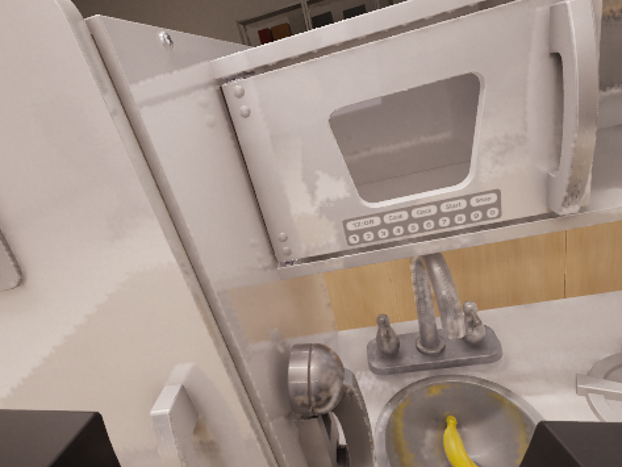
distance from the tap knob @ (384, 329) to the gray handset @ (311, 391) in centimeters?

20.4 centimetres.

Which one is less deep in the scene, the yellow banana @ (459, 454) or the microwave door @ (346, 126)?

The microwave door.

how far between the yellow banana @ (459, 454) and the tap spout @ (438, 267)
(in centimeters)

20.6 centimetres.

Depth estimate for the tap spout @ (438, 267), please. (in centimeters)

30.9 centimetres.

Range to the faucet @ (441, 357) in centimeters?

42.0 centimetres.

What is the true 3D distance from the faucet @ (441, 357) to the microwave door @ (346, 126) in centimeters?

30.4 centimetres.

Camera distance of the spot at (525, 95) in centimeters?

21.8 centimetres.

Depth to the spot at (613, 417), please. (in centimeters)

32.0 centimetres.

